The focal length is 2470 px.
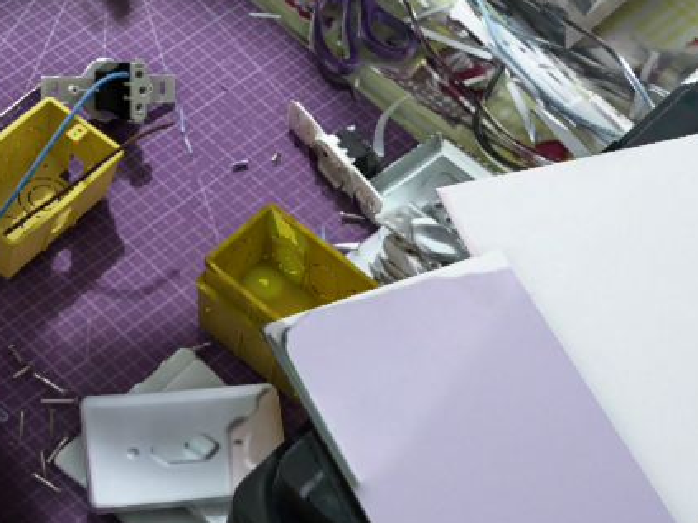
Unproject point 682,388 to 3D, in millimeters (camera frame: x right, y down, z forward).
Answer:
(180, 68, 1350)

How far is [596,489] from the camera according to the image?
129.1 cm

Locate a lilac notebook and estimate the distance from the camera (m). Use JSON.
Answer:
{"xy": [514, 505], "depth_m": 1.276}

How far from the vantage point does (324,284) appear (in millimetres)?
1490

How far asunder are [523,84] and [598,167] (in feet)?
0.789

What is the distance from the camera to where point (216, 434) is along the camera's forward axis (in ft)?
4.716

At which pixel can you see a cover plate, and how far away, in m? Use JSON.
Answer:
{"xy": [147, 471], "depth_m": 1.415}

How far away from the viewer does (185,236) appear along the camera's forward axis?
1.543m

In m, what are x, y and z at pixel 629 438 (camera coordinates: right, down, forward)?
(0.149, 0.093, 1.325)

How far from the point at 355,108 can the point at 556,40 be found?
0.525ft

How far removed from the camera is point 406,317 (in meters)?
1.334

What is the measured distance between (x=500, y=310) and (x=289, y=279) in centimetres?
20.0

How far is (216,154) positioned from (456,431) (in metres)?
0.359

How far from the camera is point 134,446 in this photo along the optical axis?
142.3 centimetres

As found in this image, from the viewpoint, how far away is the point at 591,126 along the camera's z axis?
64.72 inches

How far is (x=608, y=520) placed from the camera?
128.1cm
